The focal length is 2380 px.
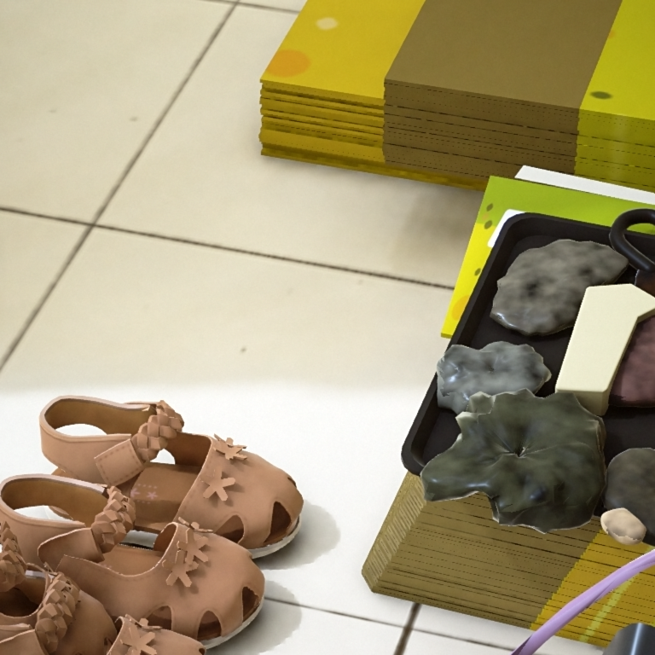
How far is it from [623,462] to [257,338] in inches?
14.02

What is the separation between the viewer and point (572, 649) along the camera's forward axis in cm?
127.5

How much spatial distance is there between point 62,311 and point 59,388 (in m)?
0.077

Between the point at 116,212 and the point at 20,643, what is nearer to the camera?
the point at 20,643

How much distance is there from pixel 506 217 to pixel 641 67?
179 millimetres

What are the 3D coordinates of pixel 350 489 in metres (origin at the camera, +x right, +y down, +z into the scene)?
(0.014, 0.094, 1.377)

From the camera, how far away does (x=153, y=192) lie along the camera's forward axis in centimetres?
161.4

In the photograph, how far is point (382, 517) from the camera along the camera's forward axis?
4.455 ft

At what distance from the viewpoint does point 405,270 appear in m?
1.543

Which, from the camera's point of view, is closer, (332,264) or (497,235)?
(497,235)

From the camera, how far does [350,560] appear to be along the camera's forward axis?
52.35 inches

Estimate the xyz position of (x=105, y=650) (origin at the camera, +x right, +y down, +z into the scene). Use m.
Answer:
(-0.117, 0.171, 1.255)

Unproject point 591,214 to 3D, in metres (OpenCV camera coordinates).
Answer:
(0.154, -0.066, 1.389)

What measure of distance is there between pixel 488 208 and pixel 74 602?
355 millimetres

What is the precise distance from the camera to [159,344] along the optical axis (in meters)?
1.483

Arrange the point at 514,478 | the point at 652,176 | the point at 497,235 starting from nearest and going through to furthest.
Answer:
1. the point at 514,478
2. the point at 497,235
3. the point at 652,176

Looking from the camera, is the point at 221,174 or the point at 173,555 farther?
the point at 221,174

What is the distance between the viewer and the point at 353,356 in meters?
1.474

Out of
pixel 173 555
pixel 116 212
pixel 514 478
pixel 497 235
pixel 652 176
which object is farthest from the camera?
pixel 116 212

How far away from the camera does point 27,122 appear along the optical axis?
1683 mm

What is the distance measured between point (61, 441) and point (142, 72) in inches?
19.26

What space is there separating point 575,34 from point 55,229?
36.6 centimetres

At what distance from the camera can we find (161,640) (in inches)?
47.87
